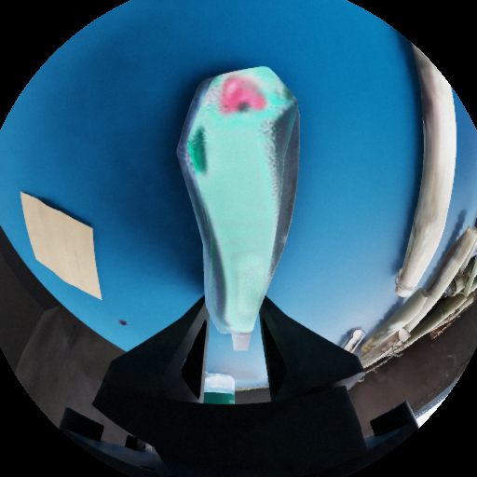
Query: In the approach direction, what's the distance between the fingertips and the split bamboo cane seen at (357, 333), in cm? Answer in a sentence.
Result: The approach-axis offset between the TCP and the split bamboo cane seen at (357, 333) is 1.9 cm.
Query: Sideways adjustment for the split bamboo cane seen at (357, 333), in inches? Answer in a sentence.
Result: Compared with the fingertips, the split bamboo cane seen at (357, 333) sits off to the side by 6.0 in right.
